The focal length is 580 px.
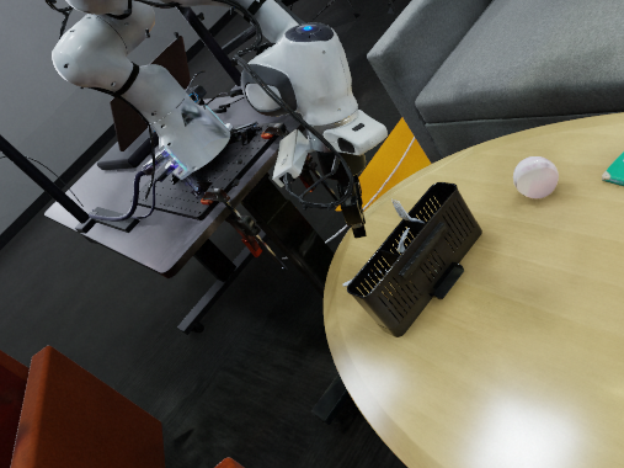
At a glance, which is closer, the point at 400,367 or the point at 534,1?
the point at 400,367

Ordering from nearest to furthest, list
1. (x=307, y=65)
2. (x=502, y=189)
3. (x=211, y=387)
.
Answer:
(x=307, y=65), (x=502, y=189), (x=211, y=387)

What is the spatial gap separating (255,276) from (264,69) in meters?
1.689

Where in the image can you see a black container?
(431, 240)

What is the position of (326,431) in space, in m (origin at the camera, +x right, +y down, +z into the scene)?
(0.042, 0.568, 1.656)

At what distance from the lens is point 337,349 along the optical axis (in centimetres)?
103.7

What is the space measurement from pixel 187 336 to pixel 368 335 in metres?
1.600

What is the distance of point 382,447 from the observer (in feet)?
4.951

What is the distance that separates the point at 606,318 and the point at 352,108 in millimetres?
464

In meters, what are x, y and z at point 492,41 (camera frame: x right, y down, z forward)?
(0.558, -0.594, 1.769)

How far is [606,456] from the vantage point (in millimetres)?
658

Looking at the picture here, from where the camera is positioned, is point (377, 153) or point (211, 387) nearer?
point (211, 387)

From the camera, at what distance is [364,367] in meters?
0.969

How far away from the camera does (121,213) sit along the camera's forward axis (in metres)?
1.574

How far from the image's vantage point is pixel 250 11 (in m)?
0.936

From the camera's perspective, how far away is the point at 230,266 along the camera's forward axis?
246.9cm

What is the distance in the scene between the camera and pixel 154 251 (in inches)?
51.08

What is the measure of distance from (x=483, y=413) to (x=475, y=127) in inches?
44.71
